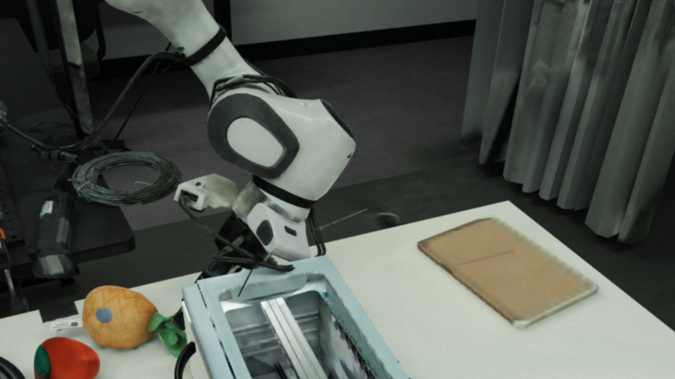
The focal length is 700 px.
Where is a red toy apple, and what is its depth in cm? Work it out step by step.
Position in the image: (80, 368)
Edge pixels: (33, 362), (95, 377)
Span in pixels = √((95 − 33)² + (377 − 362)²) = 64 px
True span ≈ 7.7 cm
Distance = focal length × true span ÷ span in pixels = 700 × 7.7 ÷ 64 = 84.2 cm
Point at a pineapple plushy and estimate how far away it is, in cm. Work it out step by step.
Position in the image: (132, 320)
Edge pixels: (115, 349), (130, 289)
Span in pixels = √((130 − 115)² + (349 − 289)²) = 62 px
True span ≈ 8.7 cm
Distance = focal length × true span ÷ span in pixels = 700 × 8.7 ÷ 62 = 98.2 cm
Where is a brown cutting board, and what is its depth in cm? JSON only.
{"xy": [535, 282], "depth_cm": 117.2}
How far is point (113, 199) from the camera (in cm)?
118.7
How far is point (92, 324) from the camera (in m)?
0.97
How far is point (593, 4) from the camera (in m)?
2.37
